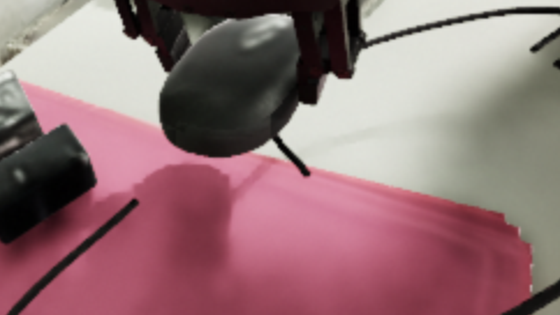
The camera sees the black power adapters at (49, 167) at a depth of 21 cm.
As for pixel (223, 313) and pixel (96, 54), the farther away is pixel (96, 54).
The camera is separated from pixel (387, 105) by 33 cm.
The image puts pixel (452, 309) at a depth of 22 cm.
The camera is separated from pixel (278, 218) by 24 cm.
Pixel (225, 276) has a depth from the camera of 22 cm.
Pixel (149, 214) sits 24 cm from the camera.
